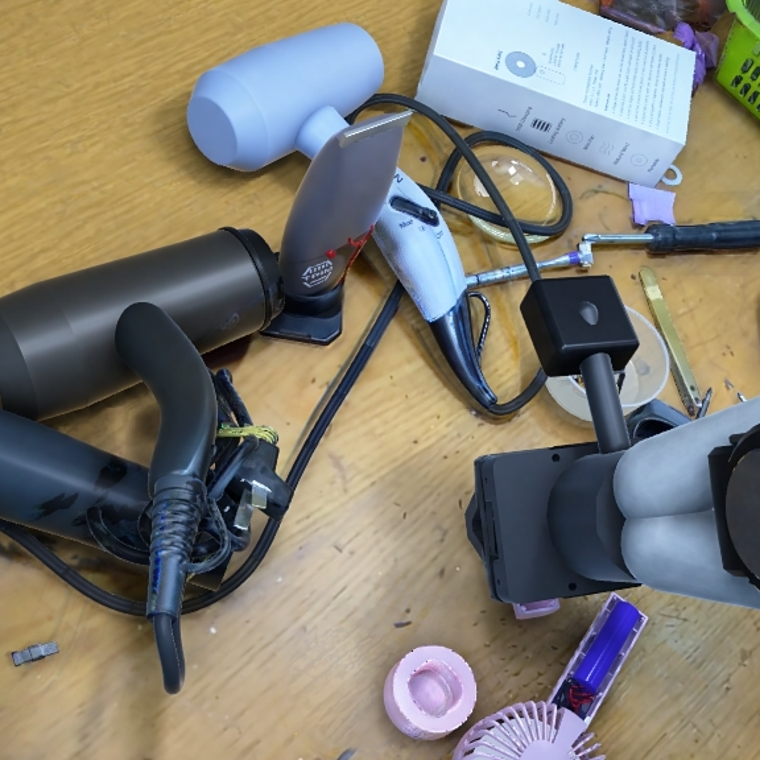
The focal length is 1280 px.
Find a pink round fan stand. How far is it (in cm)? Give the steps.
Pixel: (424, 693)
Edge pixels: (396, 726), (462, 659)
Apparent span = sqrt((462 - 396)^2 + (726 - 659)^2) = 94 px
True span: about 4.5 cm
Distance = focal length * true span / apparent span = 1280 * 4.5 / 94 = 61.3 cm
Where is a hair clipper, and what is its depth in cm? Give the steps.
Pixel: (316, 219)
Edge pixels: (302, 180), (378, 216)
Apparent span = sqrt((378 - 302)^2 + (216 - 180)^2) = 84 px
True span: about 4.4 cm
Distance = focal length * true span / apparent span = 1280 * 4.4 / 84 = 67.0 cm
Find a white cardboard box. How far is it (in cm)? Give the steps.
Pixel: (529, 83)
Edge pixels: (432, 34), (687, 124)
Apparent span = sqrt((687 - 432)^2 + (124 - 34)^2) = 270 px
True span: about 16.7 cm
Distance = focal length * true span / apparent span = 1280 * 16.7 / 270 = 79.2 cm
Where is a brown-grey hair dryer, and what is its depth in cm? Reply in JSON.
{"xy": [28, 376], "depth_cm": 59.0}
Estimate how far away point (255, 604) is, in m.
0.631
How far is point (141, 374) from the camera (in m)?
0.588
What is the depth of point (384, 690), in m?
0.627
